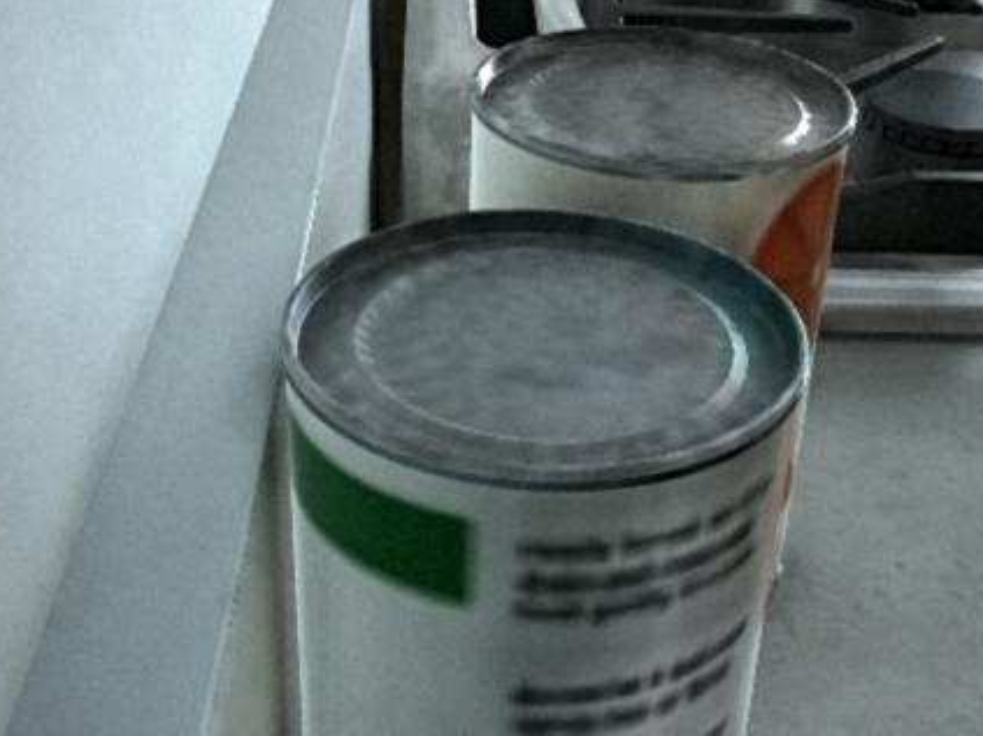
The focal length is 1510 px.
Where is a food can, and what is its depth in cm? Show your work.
Position in the image: (582, 530)
Edges: (291, 472), (787, 472)
Size in pixels = 787 - 291 = 496 px
Actual size: about 6.6 cm
Distance = focal length * actual size / size in pixels = 1510 * 6.6 / 496 = 20.1 cm
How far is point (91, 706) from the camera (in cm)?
15.8
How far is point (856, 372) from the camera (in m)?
0.423
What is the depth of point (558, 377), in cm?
20.3
